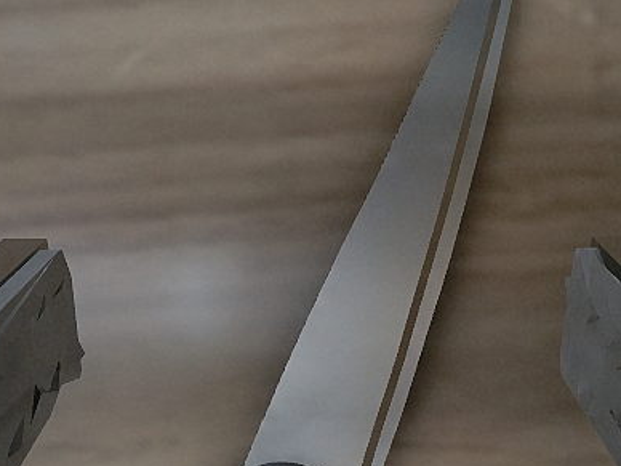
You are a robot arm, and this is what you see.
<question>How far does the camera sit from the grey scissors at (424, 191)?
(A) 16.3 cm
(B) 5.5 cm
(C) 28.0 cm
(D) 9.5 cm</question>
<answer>D</answer>
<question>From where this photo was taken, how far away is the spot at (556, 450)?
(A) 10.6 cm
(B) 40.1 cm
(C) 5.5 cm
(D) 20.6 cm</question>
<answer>A</answer>
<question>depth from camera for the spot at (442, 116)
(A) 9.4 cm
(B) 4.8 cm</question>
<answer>A</answer>
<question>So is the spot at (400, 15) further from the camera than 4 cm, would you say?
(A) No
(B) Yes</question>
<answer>B</answer>
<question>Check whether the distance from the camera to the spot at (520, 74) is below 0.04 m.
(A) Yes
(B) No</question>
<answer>B</answer>
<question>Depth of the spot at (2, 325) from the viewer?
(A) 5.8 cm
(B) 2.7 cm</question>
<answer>A</answer>
